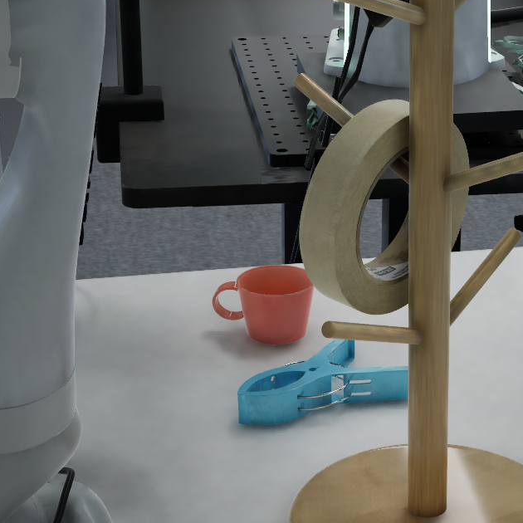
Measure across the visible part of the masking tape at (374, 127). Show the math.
True size: about 10.2 cm
Opposite edges: (354, 116), (354, 308)
Size in pixels = 308 - 116 = 192 px
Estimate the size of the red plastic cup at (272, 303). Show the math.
True size: about 7.3 cm
Opposite edges: (214, 294), (310, 310)
Size in pixels = sqrt((310 - 214)^2 + (310 - 294)^2) = 97 px
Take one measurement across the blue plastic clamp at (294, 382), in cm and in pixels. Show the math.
True size: about 10.2 cm
Opposite edges: (237, 394), (381, 366)
Size in pixels = sqrt((381 - 237)^2 + (394 - 366)^2) = 147 px
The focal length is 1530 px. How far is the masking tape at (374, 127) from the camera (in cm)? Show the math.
Depth = focal length * true size / size in pixels = 1530 * 10.2 / 192 = 81.3 cm
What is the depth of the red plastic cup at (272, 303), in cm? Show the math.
Depth = focal length * true size / size in pixels = 1530 * 7.3 / 97 = 115.1 cm
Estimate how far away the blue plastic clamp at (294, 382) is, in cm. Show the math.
Depth = focal length * true size / size in pixels = 1530 * 10.2 / 147 = 106.2 cm
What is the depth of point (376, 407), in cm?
103.2
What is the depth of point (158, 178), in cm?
140.0
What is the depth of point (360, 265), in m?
0.809
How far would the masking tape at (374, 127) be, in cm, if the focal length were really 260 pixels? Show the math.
Depth = focal length * true size / size in pixels = 260 * 10.2 / 192 = 13.8 cm
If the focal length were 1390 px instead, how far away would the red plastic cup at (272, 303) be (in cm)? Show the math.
Depth = focal length * true size / size in pixels = 1390 * 7.3 / 97 = 104.6 cm
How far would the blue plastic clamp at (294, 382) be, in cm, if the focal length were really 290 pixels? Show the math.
Depth = focal length * true size / size in pixels = 290 * 10.2 / 147 = 20.1 cm
